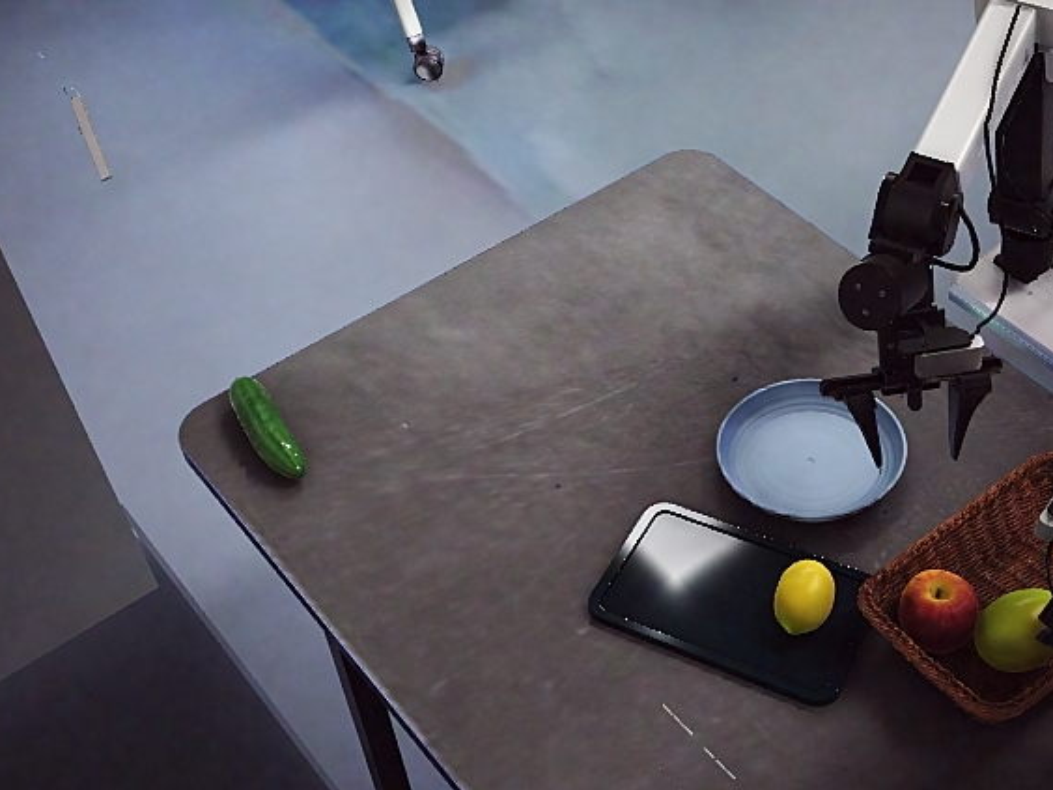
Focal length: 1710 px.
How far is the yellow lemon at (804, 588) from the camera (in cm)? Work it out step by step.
Actual size ~ 7.0 cm
Endpoints: (804, 560), (804, 633)
Size in pixels = 633 - 560 = 73 px
Distance from the camera = focal length * actual size / size in pixels = 1710 * 7.0 / 73 = 164.0 cm
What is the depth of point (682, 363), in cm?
192.0
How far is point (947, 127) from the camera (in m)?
1.55
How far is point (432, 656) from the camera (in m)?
1.67
